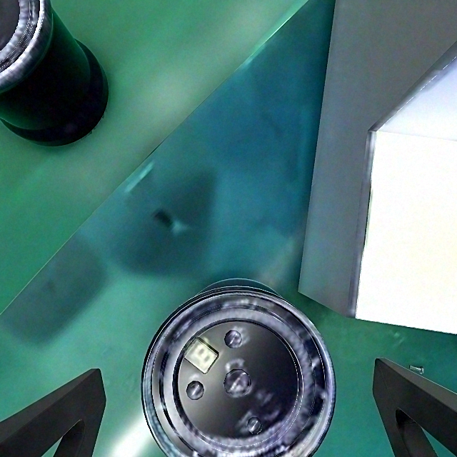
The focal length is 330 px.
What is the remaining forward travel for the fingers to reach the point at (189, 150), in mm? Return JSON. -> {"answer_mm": 121}
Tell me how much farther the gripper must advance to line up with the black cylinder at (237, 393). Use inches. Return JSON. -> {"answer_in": 0.4}
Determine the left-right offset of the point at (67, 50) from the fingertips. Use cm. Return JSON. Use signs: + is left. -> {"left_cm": 8.6}
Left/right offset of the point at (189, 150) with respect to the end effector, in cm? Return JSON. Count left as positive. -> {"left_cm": 2.8}
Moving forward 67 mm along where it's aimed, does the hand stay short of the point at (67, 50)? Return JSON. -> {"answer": true}
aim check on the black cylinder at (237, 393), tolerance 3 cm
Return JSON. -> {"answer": true}
